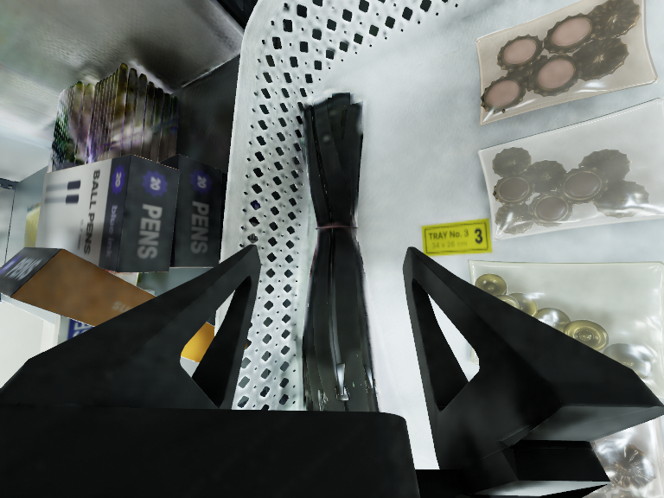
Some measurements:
(1) i need the depth for the point at <337, 259>
Report lengths in mm.
Solution: Around 173mm.
(2) In terms of distance to the camera, which is greater: the point at <392, 121> or the point at <108, 162>?
Solution: The point at <392, 121>.
(3) If I drew a straight line from the point at <431, 8> to the point at <392, 121>, how long would it be, in mm?
Solution: Around 71mm.
(4) Is the point at <496, 491> further away from the camera than the point at <431, 8>? Write 1 for yes and 0 for no.
Solution: 0
